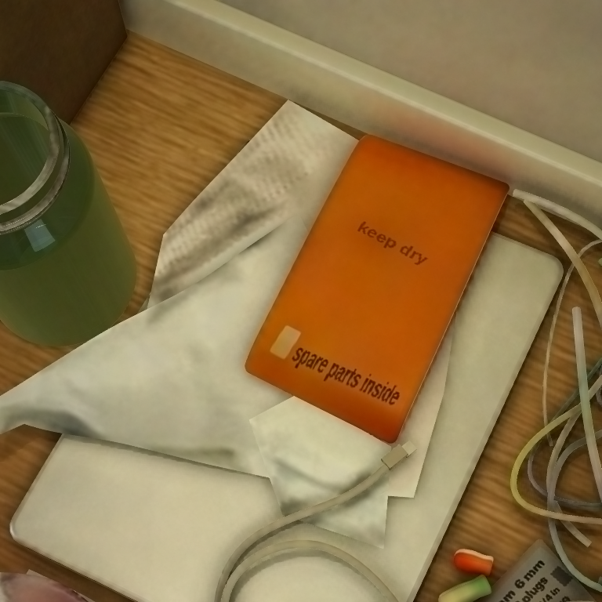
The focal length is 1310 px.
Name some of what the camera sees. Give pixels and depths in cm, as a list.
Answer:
- ear plug (477, 565): 70.9 cm
- orange packet (398, 206): 76.7 cm
- tangled cables (577, 262): 74.1 cm

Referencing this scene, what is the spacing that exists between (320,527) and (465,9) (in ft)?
0.94

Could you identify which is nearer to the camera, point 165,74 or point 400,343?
point 400,343

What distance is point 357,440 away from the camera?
725mm

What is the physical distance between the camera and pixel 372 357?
2.402 ft

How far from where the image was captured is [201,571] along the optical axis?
0.71 meters

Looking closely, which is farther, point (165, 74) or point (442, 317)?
point (165, 74)

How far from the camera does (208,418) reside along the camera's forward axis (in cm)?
73.1

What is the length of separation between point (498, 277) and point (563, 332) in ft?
0.17

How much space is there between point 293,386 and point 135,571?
13.3 cm

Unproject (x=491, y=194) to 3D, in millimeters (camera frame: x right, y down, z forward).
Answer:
(112, -63, 771)

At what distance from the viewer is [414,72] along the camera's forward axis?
757mm

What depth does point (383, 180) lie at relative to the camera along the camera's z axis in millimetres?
774

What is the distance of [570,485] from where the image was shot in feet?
2.41

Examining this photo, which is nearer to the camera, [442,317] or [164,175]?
[442,317]

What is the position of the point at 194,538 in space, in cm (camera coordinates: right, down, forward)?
(-5.8, 13.0, 71.5)

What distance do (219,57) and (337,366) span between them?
0.23m

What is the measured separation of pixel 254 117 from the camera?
828 millimetres
